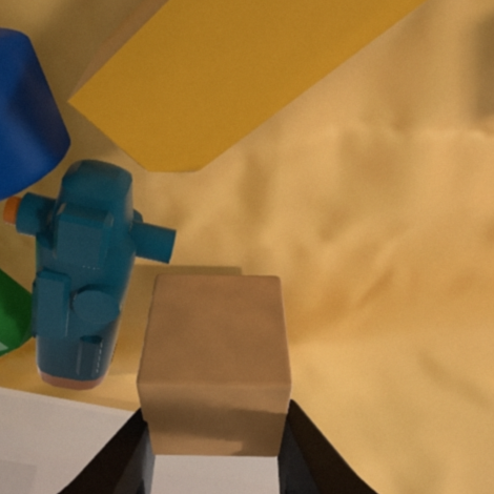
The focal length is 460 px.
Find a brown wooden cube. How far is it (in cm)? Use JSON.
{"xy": [224, 402], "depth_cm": 8.9}
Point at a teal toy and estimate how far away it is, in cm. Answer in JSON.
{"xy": [71, 273], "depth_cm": 9.3}
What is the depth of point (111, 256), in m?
0.09
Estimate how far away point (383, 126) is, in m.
0.09
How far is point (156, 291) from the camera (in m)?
0.10
